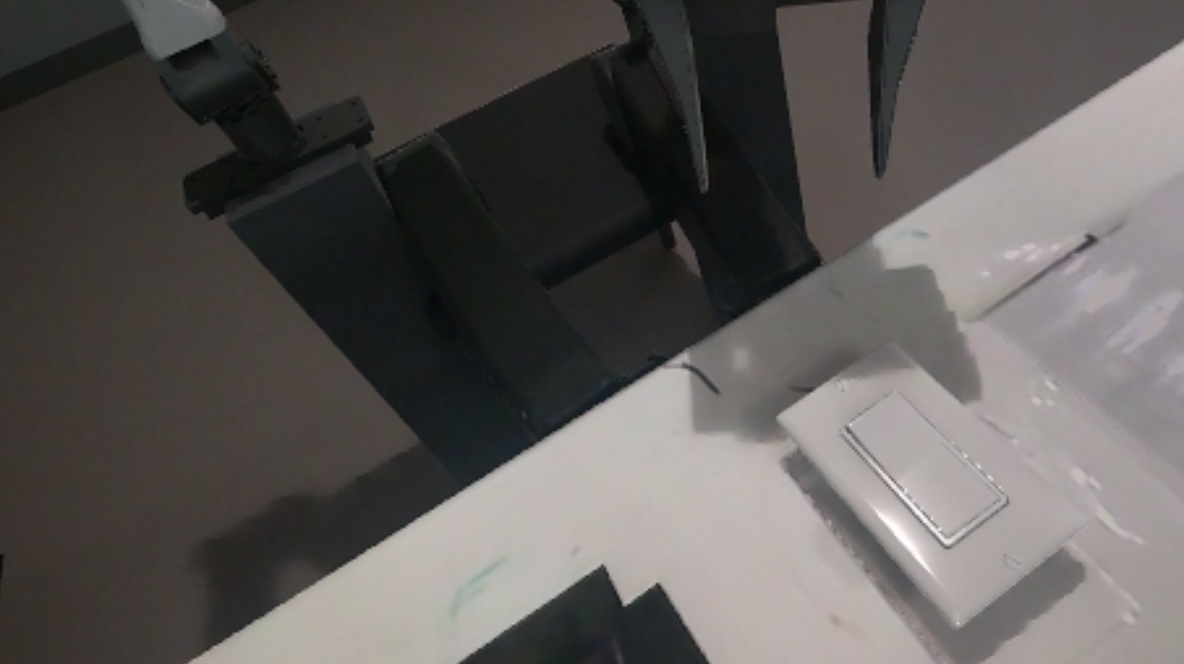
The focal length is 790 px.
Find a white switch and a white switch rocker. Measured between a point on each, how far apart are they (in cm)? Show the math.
White switch: at (957, 597), depth ≈ 28.5 cm
White switch rocker: at (939, 498), depth ≈ 30.9 cm
Difference in the image plane ≈ 2.9 cm
Depth difference = 30.9 - 28.5 = 2.4 cm
Distance = √(difference in the image plane² + depth difference²) = √(2.9² + 2.4²) = 3.8 cm
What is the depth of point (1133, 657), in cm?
28.5
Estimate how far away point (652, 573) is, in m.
0.344
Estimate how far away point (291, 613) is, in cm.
36.9
